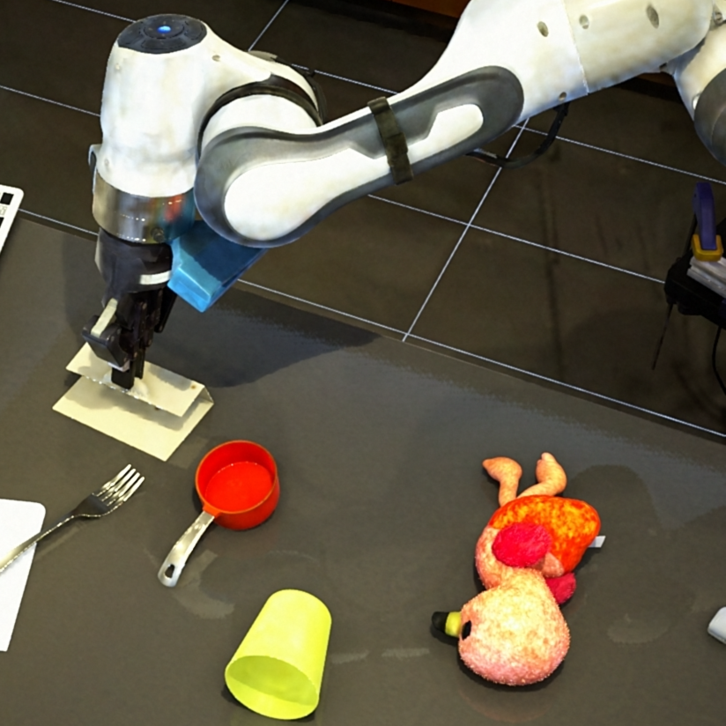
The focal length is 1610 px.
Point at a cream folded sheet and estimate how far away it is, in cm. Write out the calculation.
Location: (148, 403)
Endpoints: (115, 438), (150, 363)
Span in pixels = √((150 - 115)² + (438 - 363)²) = 83 px
Physical span ≈ 7.8 cm
Distance from the camera = focal length · physical span / span in pixels = 1610 · 7.8 / 83 = 151.3 cm
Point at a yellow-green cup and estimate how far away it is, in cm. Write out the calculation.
Location: (296, 640)
Endpoints: (267, 716), (287, 590)
Span in pixels = √((287 - 267)² + (716 - 590)²) = 128 px
Physical span ≈ 10.3 cm
Distance from the camera = focal length · physical span / span in pixels = 1610 · 10.3 / 128 = 129.6 cm
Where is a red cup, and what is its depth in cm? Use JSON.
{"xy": [247, 470], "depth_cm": 145.8}
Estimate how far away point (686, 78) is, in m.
1.28
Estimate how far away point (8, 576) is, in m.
1.40
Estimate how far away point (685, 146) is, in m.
3.14
